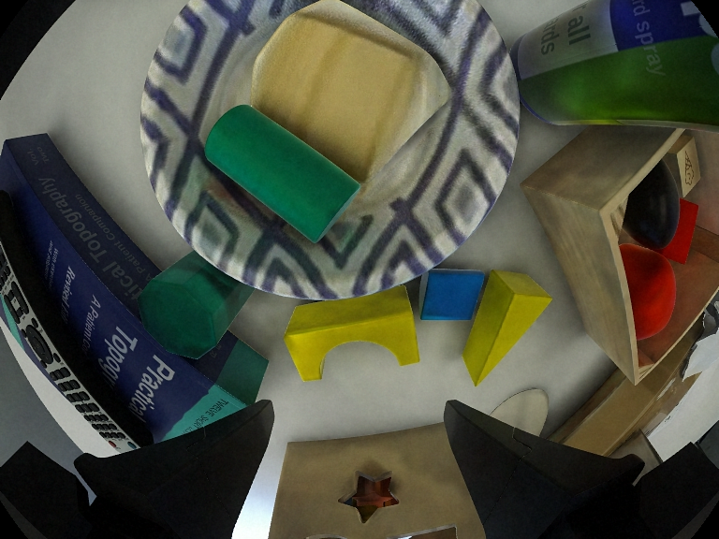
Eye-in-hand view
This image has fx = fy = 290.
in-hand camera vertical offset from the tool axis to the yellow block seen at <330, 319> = Up 26 millimeters
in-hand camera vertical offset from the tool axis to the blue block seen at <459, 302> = Up 31 millimeters
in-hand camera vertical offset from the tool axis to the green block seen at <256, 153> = Up 99 millimeters
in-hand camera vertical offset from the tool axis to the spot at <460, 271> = Up 48 millimeters
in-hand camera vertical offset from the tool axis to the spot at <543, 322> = Up 9 millimeters
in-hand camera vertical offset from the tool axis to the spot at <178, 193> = Up 87 millimeters
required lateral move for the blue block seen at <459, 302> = Right
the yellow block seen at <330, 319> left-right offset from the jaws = Left 14 millimeters
